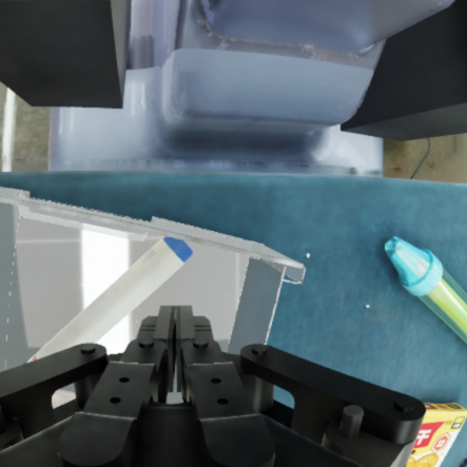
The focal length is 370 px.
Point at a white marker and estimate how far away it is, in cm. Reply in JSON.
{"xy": [118, 293], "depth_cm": 18.2}
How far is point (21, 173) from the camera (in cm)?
19.4
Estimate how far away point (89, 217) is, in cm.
14.5
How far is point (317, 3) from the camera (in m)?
0.262
